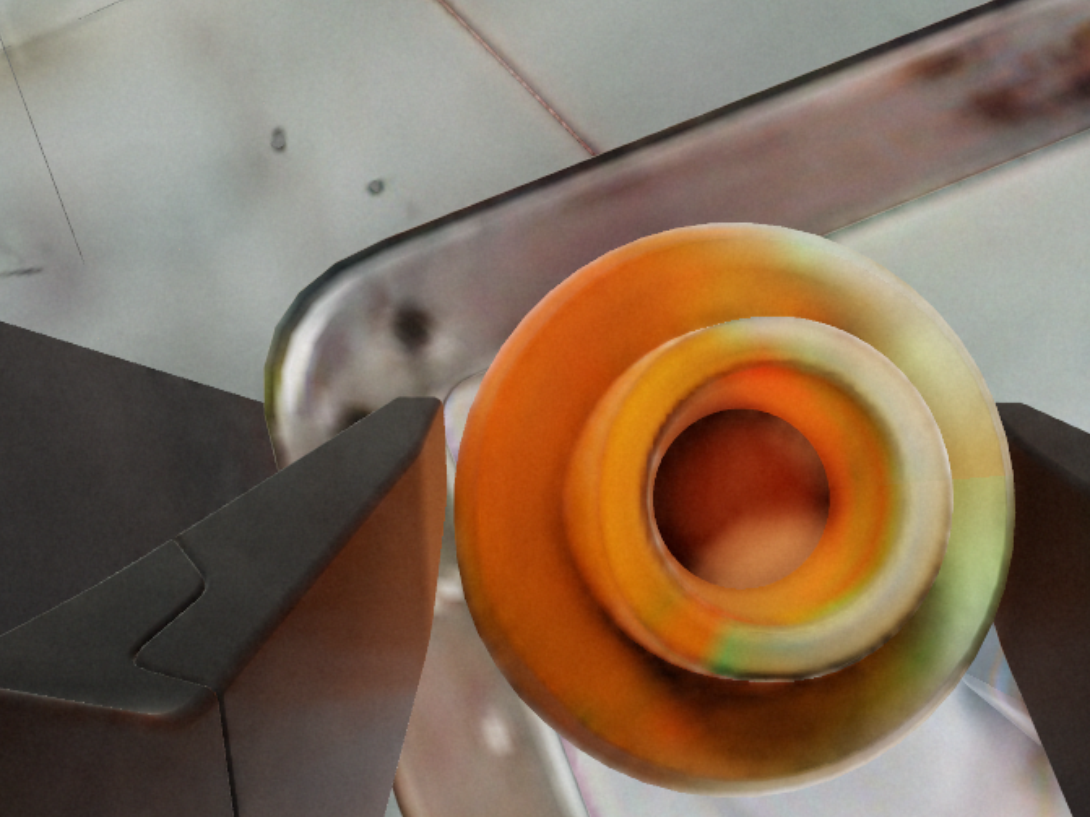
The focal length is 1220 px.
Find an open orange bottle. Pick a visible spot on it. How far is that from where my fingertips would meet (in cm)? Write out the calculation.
Where the fingertips would meet: at (680, 455), depth ≈ 11.1 cm
Open orange bottle: at (759, 518), depth ≈ 8.4 cm
Ahead = object depth - fingertip depth = 8.4 - 11.1 = -2.7 cm
Right of the fingertips ≈ 0.3 cm
Down from the fingertips ≈ 0.1 cm
Distance = √(ahead² + right² + down²) = √((-2.7)² + 0.3² + 0.1²) = 2.7 cm
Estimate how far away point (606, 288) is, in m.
0.086
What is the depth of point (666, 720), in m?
0.081
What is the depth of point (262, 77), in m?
0.891
